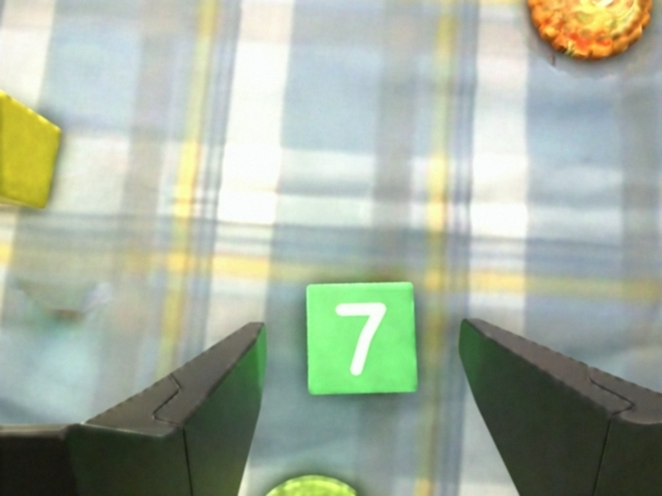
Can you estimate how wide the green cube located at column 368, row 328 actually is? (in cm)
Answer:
3.0 centimetres
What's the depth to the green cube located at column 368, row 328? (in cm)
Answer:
11.8 centimetres
